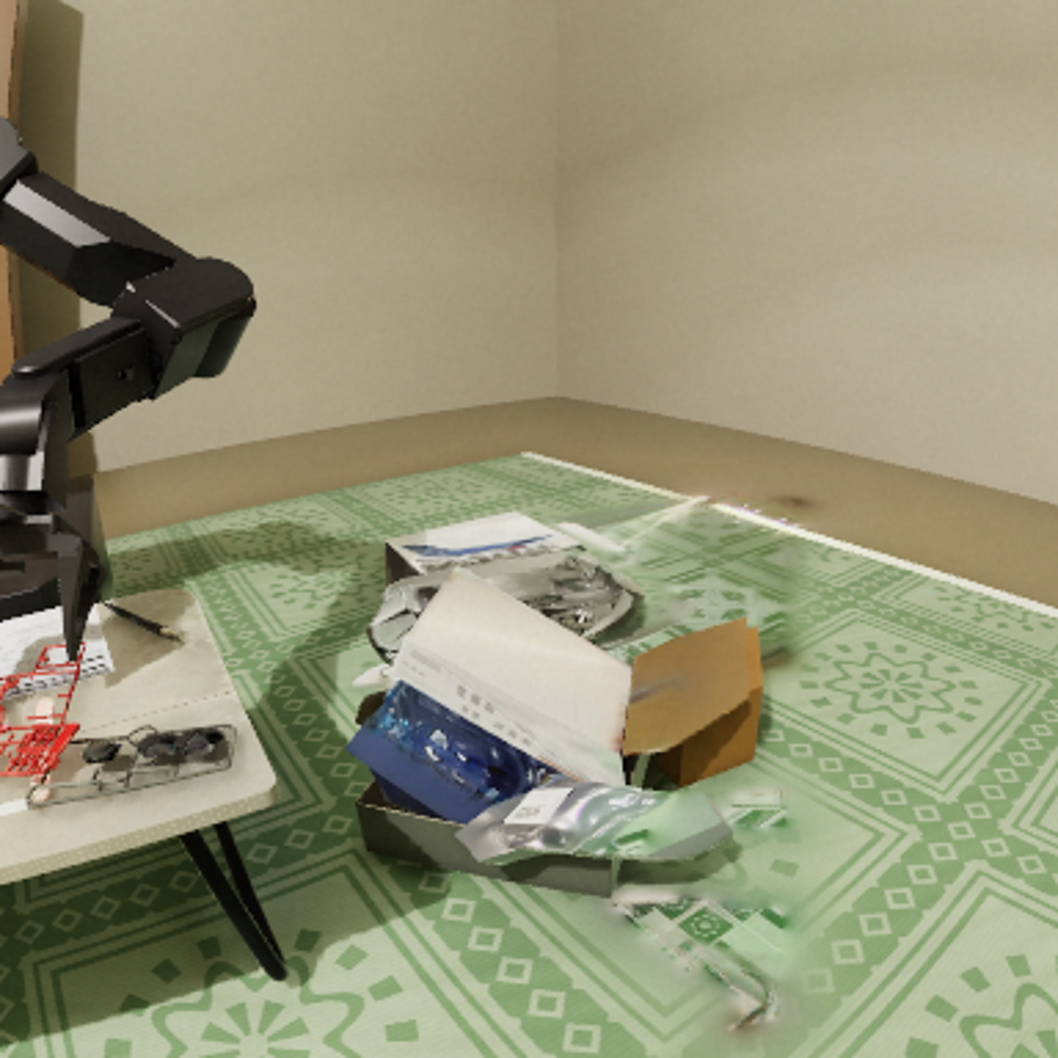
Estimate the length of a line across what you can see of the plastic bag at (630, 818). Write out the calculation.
Real span ~ 21.7 cm
Edges: (465, 824), (724, 816)
Apparent span = sqrt((724 - 465)**2 + (824 - 816)**2) = 259 px
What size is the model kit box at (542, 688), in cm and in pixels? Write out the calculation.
Real span ~ 21.3 cm
Edges: (420, 617), (622, 736)
Apparent span = sqrt((622 - 420)**2 + (736 - 617)**2) = 234 px
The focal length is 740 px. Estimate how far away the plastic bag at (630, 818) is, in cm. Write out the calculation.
Distance = focal length * real span / apparent span = 740 * 21.7 / 259 = 62.0 cm
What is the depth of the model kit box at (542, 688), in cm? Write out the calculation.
Distance = focal length * real span / apparent span = 740 * 21.3 / 234 = 67.4 cm
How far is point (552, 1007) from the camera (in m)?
0.48
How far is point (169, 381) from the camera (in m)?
0.64
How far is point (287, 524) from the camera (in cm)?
158.0
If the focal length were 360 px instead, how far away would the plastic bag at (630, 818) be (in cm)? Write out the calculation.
Distance = focal length * real span / apparent span = 360 * 21.7 / 259 = 30.2 cm
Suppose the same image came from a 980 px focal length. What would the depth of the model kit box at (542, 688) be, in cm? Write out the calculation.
Distance = focal length * real span / apparent span = 980 * 21.3 / 234 = 89.2 cm
